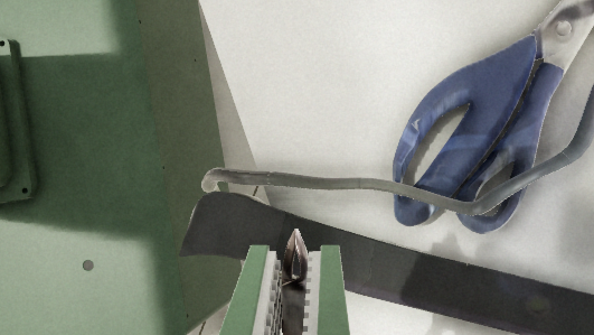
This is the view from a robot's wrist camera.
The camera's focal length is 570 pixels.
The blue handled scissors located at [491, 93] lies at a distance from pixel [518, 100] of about 1.1 cm.
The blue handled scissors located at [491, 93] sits 20.2 cm from the camera.
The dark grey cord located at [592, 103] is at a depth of 17.3 cm.
